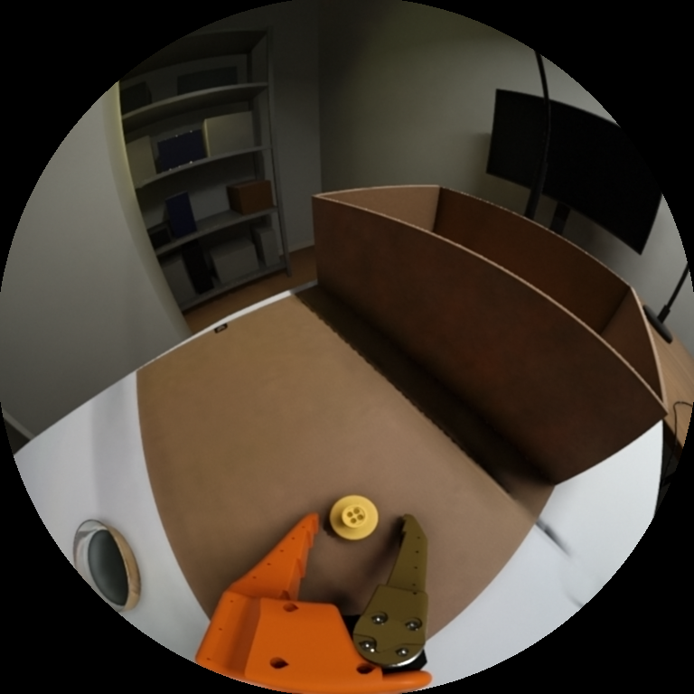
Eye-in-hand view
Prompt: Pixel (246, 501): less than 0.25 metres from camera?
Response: Yes

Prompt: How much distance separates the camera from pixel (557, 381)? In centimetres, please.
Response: Depth: 9.5 centimetres.

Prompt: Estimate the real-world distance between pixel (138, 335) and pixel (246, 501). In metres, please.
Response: 0.682 metres or so.

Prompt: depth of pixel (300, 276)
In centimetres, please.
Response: Close to 169.9 centimetres.

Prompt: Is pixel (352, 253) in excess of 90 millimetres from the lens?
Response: Yes

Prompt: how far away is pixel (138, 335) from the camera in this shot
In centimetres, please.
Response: It's roughly 51.6 centimetres from the lens.

